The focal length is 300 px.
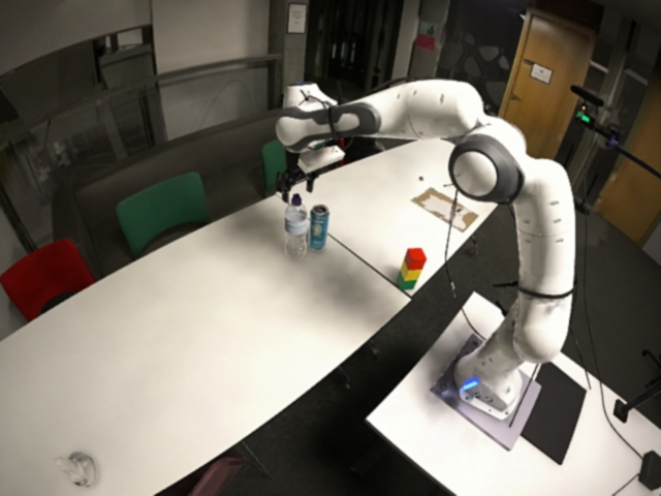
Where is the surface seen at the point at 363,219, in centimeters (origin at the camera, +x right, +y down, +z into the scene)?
(13.5, -11.8, 123.4)

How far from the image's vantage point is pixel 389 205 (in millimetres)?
1331

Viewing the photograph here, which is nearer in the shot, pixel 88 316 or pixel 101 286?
pixel 88 316

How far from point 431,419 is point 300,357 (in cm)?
39.0

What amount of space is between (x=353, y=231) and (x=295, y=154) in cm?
49.2

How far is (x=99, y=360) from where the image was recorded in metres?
0.659

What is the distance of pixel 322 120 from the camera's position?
0.529 meters

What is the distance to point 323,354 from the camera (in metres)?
0.787

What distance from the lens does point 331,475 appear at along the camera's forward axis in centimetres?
108.5

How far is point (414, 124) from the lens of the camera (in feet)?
1.513

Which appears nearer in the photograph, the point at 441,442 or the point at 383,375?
the point at 441,442

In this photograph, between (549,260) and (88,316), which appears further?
(88,316)

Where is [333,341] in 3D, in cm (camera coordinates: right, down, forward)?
(0.7, 26.5, 82.0)

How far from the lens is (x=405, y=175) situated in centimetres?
155.8

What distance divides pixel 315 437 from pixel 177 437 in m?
0.842

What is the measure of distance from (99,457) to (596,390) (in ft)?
5.052

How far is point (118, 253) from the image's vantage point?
1400 mm
